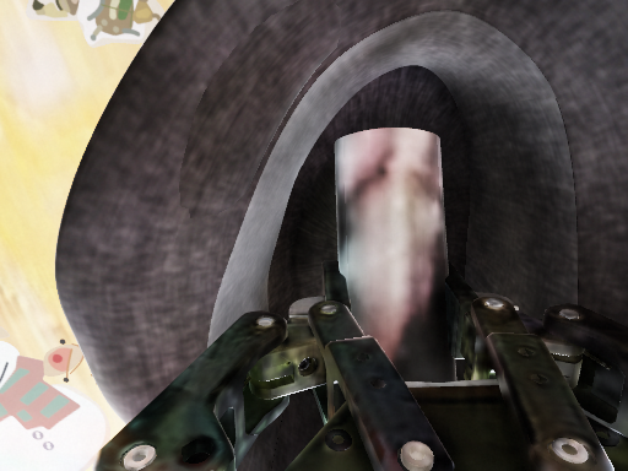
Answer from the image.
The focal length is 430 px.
I want to know how far the spot at pixel 502,319 is from the camera. Report lengths in cm. Just the number.
12
Distance from the spot at pixel 266,172 to the spot at pixel 207,133 (cm)? Just the number.
3
From this vantage point, how far off is the spot at pixel 180,434 (cm)? Just the number.
8
The spot at pixel 266,172 is how far from the camera (cm)? Just the number.
15
I need to know which of the spot at pixel 177,308 and the spot at pixel 250,25 is farther from the camera.
spot at pixel 177,308
Is the spot at pixel 207,133 at less than 7 cm from the camera? (Y/N)
N
How far does the spot at pixel 342,183 lie from the point of view of this shot (cm)? Just the number.
15
